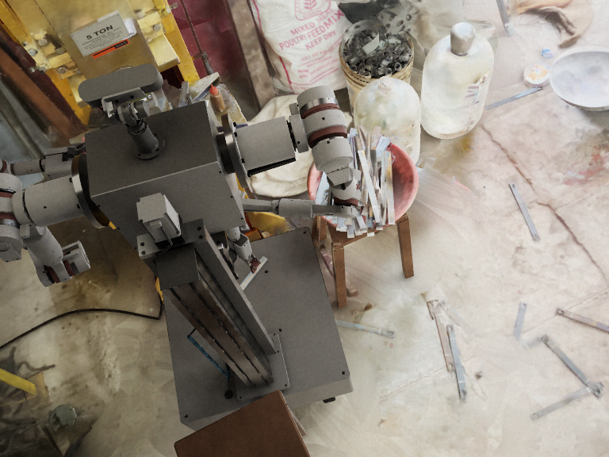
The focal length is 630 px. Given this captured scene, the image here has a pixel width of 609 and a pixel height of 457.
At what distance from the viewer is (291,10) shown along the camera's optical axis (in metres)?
2.550

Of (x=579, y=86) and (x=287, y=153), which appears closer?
(x=287, y=153)

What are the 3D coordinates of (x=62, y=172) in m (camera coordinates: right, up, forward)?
(-0.698, 0.161, 1.805)

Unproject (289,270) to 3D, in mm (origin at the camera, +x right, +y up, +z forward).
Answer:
(-51, -144, 2171)

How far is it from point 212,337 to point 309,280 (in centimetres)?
66.3

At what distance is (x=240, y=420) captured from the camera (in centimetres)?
179.3

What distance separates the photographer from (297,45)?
2678mm

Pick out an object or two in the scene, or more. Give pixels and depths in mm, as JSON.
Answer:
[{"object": "punched metal strip", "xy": [459, 374], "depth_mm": 2309}, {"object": "stained strip", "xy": [387, 155], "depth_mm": 2122}, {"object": "large translucent plastic jug", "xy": [443, 105], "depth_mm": 2578}]

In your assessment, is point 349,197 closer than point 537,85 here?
Yes

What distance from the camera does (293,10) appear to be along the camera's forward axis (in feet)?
8.368

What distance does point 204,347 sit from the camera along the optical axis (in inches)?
82.07

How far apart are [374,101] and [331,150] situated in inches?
45.62

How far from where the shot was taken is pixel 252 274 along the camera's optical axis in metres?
2.178

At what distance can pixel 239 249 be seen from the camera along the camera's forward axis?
1928mm

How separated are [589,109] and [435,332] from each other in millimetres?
1204

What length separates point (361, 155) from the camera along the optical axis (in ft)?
6.960

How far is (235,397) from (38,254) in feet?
2.502

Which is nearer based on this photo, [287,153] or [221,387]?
[287,153]
